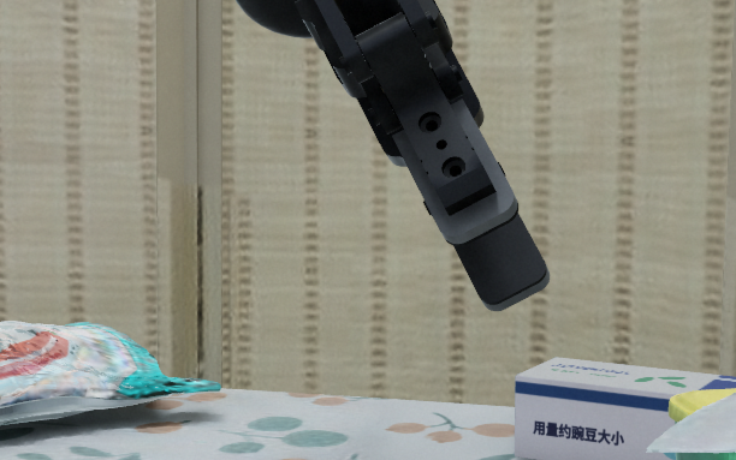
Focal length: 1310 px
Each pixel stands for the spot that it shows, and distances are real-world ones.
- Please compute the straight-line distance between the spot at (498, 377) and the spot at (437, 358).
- 6.1 cm.
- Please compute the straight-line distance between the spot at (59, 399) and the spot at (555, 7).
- 61.5 cm.
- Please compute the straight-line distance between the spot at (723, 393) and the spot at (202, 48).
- 85.2 cm.
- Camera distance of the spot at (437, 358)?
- 121.1 cm.
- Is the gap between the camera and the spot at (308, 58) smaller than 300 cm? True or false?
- True.
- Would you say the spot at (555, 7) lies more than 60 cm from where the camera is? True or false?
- True.
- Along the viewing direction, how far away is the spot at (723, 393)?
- 51.5 cm.
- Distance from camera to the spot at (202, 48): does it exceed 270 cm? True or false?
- False.
